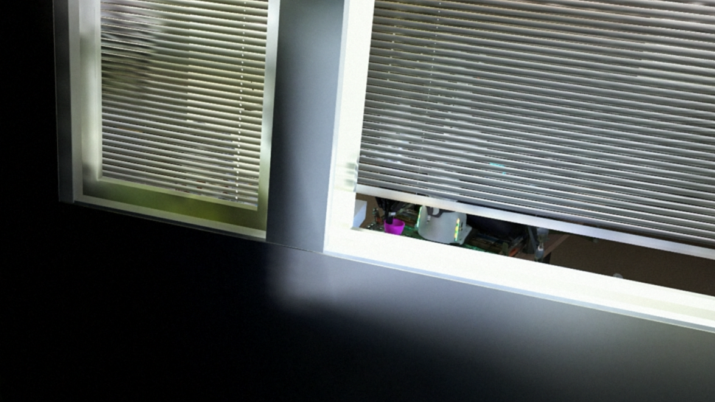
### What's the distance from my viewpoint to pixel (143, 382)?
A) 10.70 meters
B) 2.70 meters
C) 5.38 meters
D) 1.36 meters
B

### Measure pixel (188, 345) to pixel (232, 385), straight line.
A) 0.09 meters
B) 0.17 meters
B

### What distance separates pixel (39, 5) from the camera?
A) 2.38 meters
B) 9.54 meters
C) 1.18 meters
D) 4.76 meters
A

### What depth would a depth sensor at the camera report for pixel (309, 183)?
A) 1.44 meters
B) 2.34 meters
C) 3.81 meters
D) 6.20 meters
B

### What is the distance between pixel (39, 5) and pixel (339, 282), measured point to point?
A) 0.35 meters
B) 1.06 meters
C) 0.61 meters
B

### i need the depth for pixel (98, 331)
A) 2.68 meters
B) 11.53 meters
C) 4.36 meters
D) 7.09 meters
A

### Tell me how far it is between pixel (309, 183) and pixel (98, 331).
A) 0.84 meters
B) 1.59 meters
A

